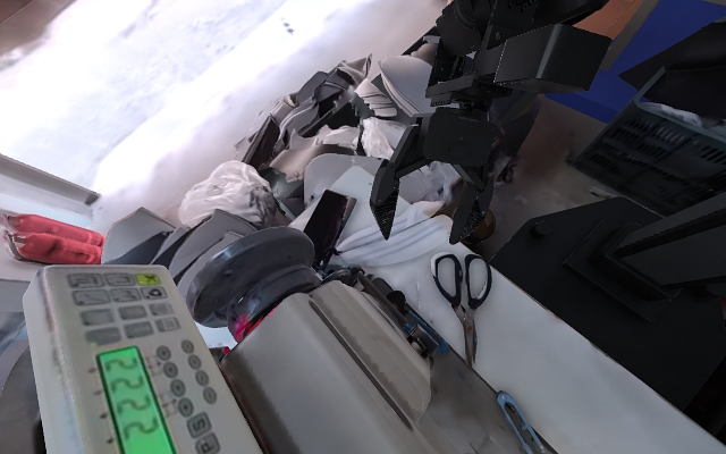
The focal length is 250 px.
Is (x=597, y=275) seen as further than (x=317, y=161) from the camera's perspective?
Yes

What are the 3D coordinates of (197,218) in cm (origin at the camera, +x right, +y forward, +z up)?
(-50.5, 75.1, 2.6)

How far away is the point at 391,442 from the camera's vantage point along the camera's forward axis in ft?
0.505

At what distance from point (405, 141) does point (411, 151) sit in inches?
0.60

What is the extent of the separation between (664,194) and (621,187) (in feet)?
0.436

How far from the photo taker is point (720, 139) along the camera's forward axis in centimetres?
76.8

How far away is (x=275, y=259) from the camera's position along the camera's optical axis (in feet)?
0.798

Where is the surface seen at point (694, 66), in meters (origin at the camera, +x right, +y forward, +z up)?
(1.096, 0.810, 0.530)

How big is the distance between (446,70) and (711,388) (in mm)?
1191

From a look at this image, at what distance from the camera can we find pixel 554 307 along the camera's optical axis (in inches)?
30.87

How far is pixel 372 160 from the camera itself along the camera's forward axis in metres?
0.629

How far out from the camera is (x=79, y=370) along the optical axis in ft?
0.406

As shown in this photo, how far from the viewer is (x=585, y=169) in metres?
1.168

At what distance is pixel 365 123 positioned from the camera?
77.6 centimetres

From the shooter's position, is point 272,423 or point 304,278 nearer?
point 272,423

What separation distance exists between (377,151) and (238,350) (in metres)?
0.611

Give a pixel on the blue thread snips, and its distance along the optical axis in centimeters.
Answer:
[501, 394], 32.7 centimeters

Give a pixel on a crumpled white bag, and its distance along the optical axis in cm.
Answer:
[255, 196], 79.0 cm

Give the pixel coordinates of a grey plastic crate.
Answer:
(684, 157)

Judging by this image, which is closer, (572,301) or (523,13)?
(523,13)

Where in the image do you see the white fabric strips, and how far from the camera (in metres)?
(395, 247), 0.429 metres
